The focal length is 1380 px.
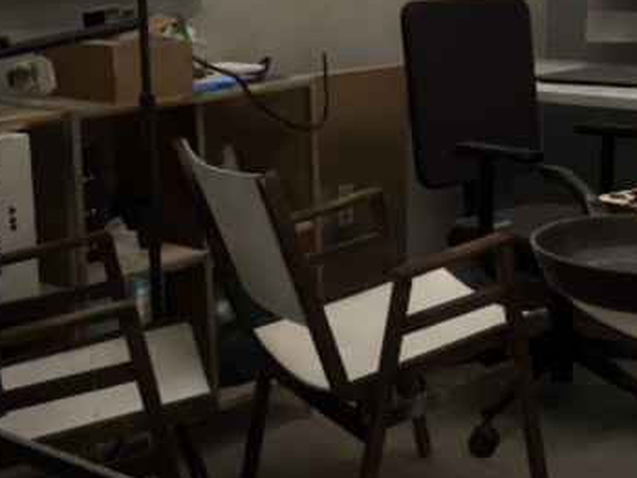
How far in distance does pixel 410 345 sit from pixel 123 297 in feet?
1.780

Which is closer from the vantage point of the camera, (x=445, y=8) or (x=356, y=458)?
(x=356, y=458)

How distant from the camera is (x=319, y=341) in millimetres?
2311

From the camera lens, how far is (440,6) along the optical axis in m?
3.199

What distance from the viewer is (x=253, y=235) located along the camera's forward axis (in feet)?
7.765

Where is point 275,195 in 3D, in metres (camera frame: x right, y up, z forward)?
(-0.069, 0.071, 2.224)

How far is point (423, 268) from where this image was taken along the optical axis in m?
2.311

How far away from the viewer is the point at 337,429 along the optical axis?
319.1 centimetres

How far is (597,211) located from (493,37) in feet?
5.468

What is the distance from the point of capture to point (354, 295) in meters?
2.809

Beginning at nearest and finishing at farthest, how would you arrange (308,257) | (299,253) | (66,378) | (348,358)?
(66,378)
(299,253)
(348,358)
(308,257)

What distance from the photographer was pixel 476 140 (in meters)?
3.289

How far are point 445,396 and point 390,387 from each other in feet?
0.388

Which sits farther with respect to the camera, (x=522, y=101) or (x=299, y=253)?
(x=522, y=101)

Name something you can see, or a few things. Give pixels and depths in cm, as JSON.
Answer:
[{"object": "guest chair", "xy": [356, 354], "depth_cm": 261.5}]

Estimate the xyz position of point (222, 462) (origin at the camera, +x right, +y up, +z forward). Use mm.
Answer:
(-209, -487, 3011)

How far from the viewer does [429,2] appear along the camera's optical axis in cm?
317.8

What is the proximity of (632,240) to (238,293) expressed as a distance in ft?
3.804
